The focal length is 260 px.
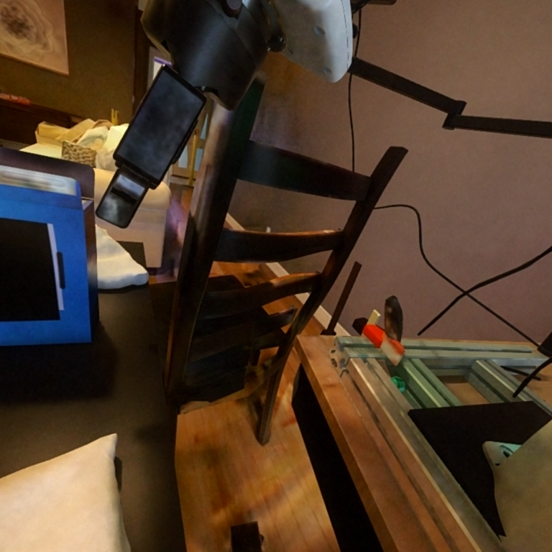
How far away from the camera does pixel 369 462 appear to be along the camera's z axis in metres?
0.247

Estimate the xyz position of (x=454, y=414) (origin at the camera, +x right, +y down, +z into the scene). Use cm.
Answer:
(18.4, 14.3, 26.9)

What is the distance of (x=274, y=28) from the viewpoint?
17.9 cm

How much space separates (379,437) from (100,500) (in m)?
0.235

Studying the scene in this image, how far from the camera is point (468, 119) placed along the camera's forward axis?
62.5 centimetres

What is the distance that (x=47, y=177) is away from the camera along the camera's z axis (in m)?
0.192

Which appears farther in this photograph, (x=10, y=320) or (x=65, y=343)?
(x=65, y=343)

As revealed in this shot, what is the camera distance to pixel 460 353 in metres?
0.398

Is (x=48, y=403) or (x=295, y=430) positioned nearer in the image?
(x=48, y=403)

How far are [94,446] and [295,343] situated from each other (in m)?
0.272

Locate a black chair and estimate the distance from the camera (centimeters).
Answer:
(193,364), 67.0 centimeters

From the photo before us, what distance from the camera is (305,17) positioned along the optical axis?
0.145m

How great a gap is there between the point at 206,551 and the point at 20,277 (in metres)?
0.877

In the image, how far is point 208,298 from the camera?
1.521 ft

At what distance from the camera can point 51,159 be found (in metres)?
0.222

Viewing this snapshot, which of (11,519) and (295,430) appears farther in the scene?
(295,430)

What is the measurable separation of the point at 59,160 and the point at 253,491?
101.8cm

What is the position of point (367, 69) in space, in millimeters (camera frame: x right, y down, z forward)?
(197, -444, 560)
